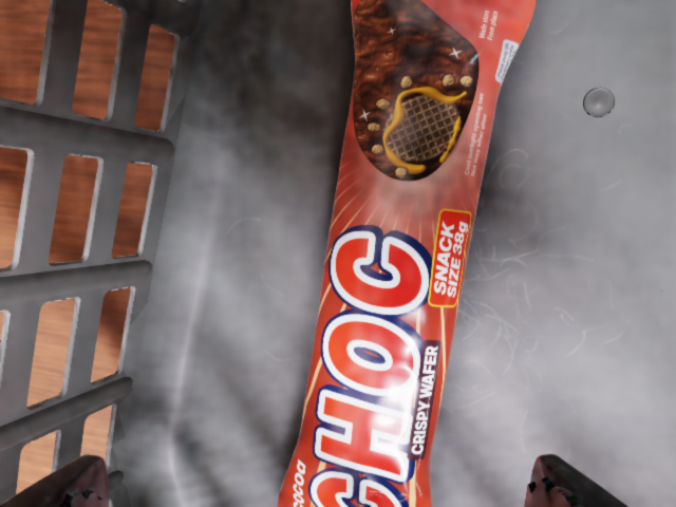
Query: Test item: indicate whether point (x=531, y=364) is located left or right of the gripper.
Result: right
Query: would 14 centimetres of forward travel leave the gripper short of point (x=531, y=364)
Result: no
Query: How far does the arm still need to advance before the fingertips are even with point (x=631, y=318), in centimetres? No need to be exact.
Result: 8 centimetres.
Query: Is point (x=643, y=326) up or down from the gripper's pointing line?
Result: It's down.
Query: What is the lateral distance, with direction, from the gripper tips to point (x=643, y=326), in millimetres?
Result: Close to 84 millimetres to the right.
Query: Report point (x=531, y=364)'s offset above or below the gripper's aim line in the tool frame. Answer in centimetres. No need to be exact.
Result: It's 3 centimetres down.
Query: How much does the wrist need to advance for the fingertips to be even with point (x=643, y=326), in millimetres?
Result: 79 millimetres from the fingertips.
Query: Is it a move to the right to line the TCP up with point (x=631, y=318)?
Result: yes
